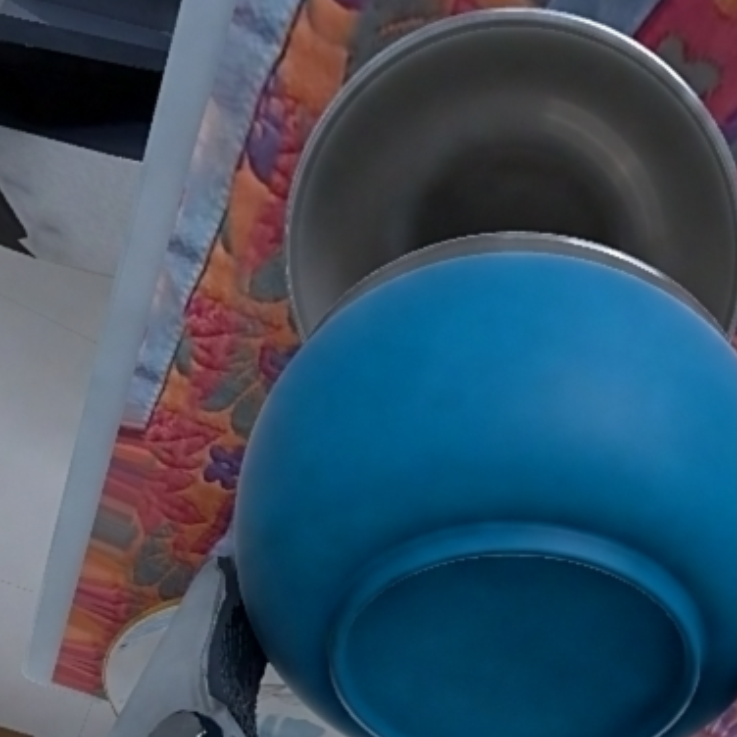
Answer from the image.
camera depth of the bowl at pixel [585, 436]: 0.069 meters
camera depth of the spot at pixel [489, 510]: 0.073 meters
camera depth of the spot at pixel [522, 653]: 0.082 meters
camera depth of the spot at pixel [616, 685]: 0.081 meters
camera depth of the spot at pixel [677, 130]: 0.141 meters
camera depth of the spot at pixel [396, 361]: 0.084 meters
